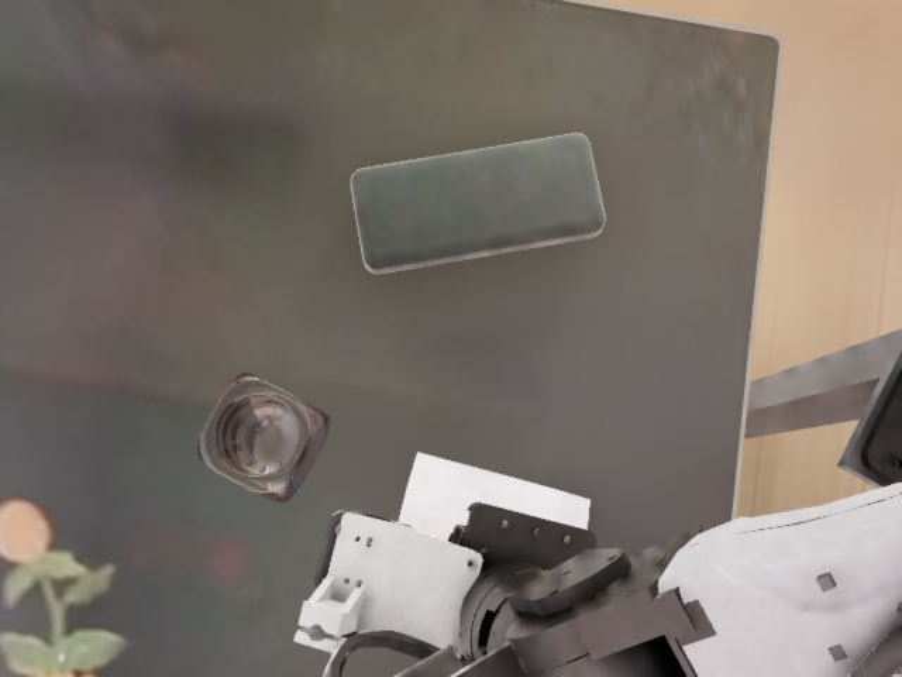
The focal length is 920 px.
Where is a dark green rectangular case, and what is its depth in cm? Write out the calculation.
Position in the image: (434, 216)
Edges: (356, 223), (598, 183)
Size in pixels = √((598 − 356)² + (223 − 183)²) = 245 px
Real size ≈ 15.4 cm
Distance = focal length × real size / size in pixels = 920 × 15.4 / 245 = 57.8 cm
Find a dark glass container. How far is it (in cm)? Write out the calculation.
Position in the image: (251, 454)
Edges: (212, 411), (312, 464)
Size in pixels = √((312 − 212)² + (464 − 411)²) = 113 px
Real size ≈ 6.8 cm
Distance = focal length × real size / size in pixels = 920 × 6.8 / 113 = 55.4 cm
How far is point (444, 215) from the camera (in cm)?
57.5
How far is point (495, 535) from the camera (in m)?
0.445
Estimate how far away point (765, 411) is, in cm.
90.1
